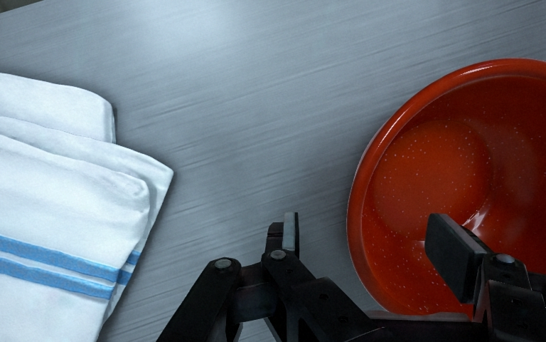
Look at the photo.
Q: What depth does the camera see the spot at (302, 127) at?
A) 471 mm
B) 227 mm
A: B
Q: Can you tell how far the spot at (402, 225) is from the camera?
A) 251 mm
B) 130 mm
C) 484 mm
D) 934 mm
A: A
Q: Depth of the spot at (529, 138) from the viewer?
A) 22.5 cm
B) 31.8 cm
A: A
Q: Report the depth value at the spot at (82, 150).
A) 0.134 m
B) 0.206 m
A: B
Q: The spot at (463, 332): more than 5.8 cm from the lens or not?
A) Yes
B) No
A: A
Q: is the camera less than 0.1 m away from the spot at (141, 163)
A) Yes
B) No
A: B
